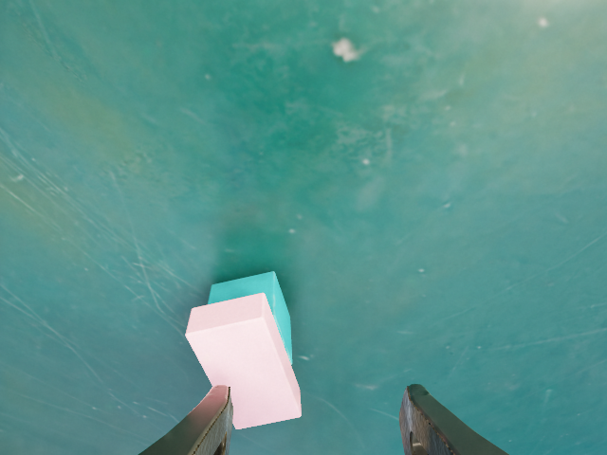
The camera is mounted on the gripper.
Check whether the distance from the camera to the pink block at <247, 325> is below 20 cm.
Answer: yes
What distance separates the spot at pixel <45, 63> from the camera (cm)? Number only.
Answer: 13.6
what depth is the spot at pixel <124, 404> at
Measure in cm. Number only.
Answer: 22.6
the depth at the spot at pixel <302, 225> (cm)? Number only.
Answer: 17.4
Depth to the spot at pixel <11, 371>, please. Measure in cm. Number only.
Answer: 20.8
